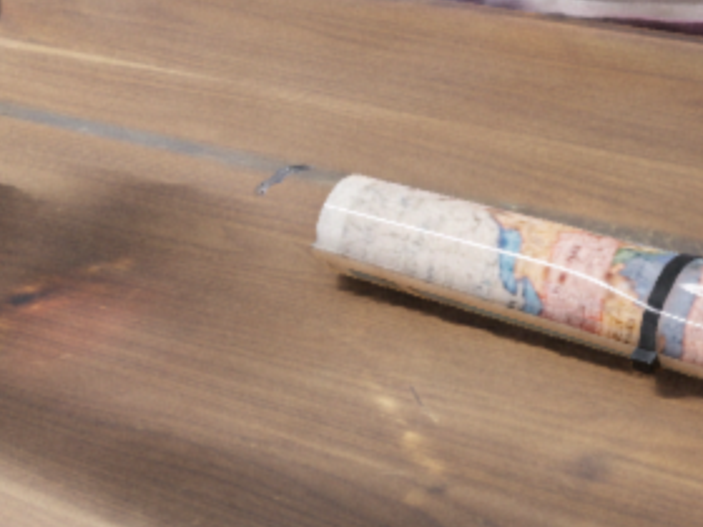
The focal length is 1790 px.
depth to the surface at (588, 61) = 132.8cm
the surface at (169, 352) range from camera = 106.7cm
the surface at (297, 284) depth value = 111.5cm
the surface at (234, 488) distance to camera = 95.3cm
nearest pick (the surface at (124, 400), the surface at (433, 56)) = the surface at (124, 400)
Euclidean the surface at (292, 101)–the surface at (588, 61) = 21.8cm
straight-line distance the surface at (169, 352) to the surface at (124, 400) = 5.0cm
